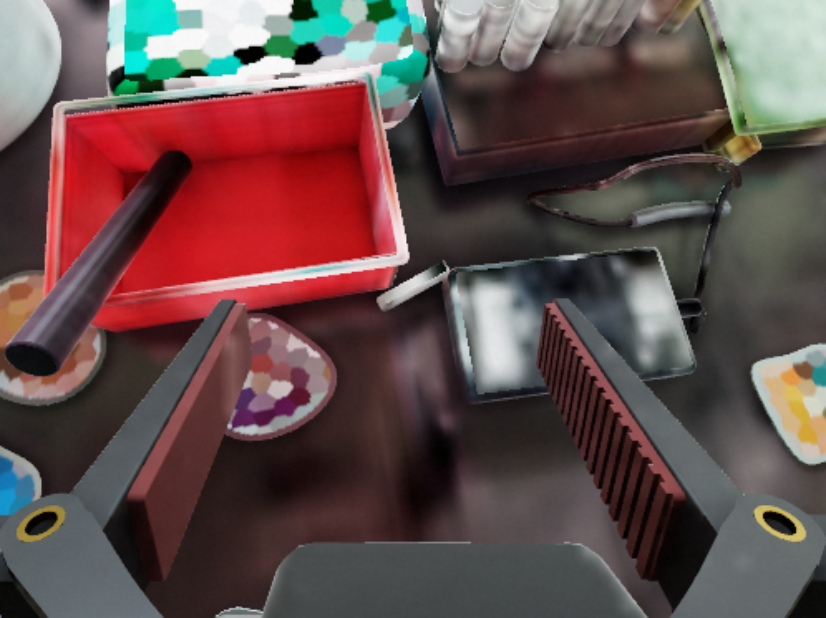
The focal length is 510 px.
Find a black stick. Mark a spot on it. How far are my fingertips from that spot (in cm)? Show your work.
Where the fingertips would meet: at (393, 311), depth ≈ 16.5 cm
Black stick: at (48, 325), depth ≈ 16.0 cm
Ahead = object depth - fingertip depth = 16.0 - 16.5 = -0.5 cm
Right of the fingertips ≈ -10.9 cm
Down from the fingertips ≈ 0.4 cm
Straight-line distance = sqrt(ahead^2 + right^2 + down^2) = sqrt((-0.5)^2 + (-10.9)^2 + 0.4^2) = 10.9 cm
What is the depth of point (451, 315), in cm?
23.7
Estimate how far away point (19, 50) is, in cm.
25.2
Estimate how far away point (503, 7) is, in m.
0.224
